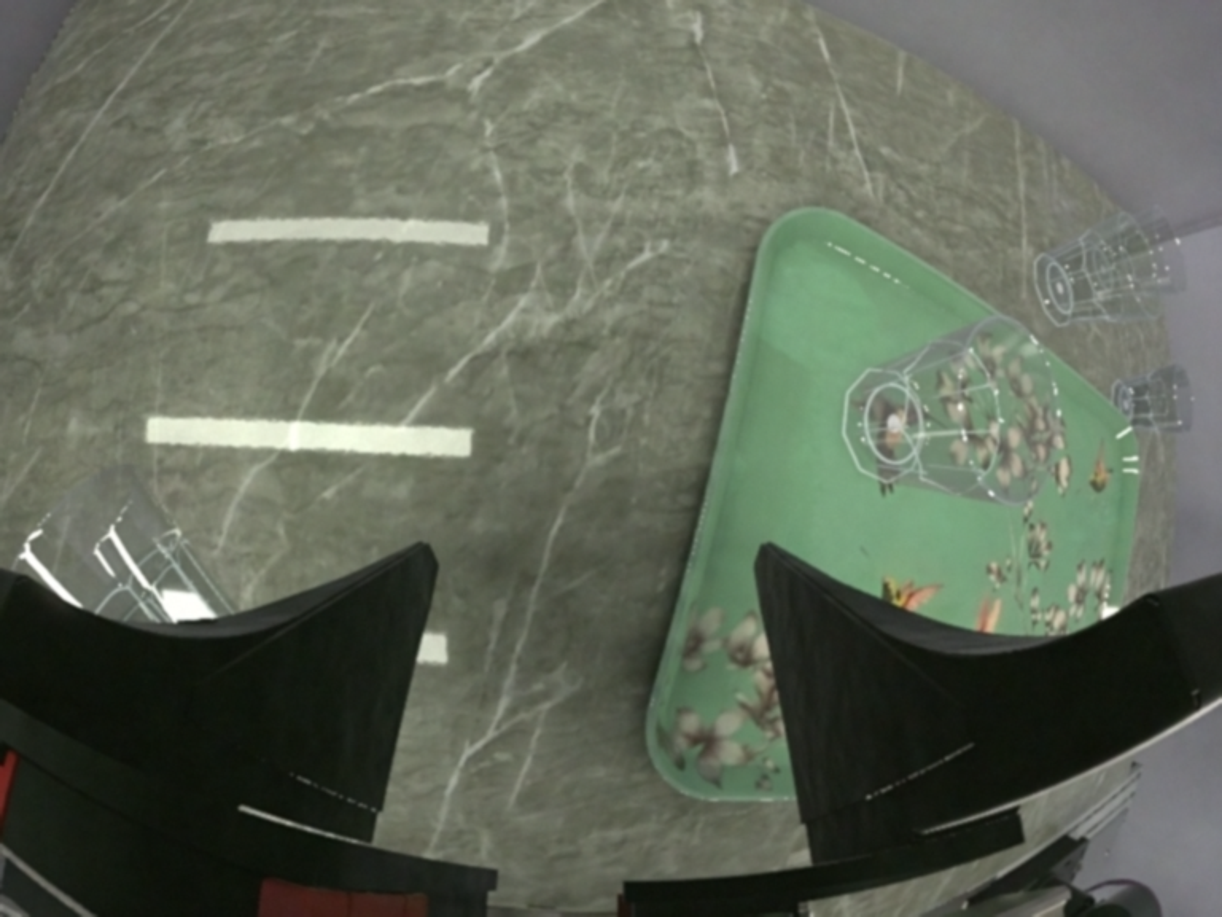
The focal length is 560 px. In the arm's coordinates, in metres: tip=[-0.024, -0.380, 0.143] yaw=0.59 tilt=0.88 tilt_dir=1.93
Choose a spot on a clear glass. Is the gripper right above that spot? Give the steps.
Clear glass: at (1001, 397)
Spot straight below the gripper: (538, 510)
Gap right in the picture: about 0.222 m
Gap up in the picture: about 0.053 m
Picture right, in the arm's axes = (cos(yaw), sin(yaw)) = (cos(0.59), sin(0.59)) = (0.831, 0.556)
Picture up, in the arm's axes = (-sin(yaw), cos(yaw)) = (-0.556, 0.831)
Move = gap right * picture right + gap up * picture up = 0.222 * (0.831, 0.556) + 0.053 * (-0.556, 0.831) = (0.155, 0.167) m
New position = tip + move = (-0.024, -0.380) + (0.155, 0.167) = (0.131, -0.213) m
Length of the move = sqrt(0.155^2 + 0.167^2) = 0.228 m
Lined up (within 0.02 m)? 0.228 >= 0.02, so no
